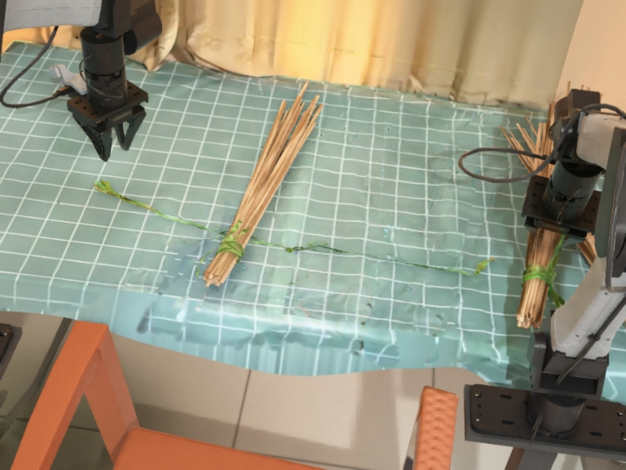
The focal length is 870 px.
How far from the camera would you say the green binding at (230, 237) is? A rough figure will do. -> Around 127 cm.
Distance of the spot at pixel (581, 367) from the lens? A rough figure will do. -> Around 102 cm.
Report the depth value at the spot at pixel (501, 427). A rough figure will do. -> Around 108 cm.
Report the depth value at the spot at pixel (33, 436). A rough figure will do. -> Around 106 cm.
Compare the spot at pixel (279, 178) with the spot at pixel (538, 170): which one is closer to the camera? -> The spot at pixel (538, 170).
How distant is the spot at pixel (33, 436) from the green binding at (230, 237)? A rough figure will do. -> Around 39 cm.
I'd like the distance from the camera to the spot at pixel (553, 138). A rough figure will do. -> Around 107 cm.
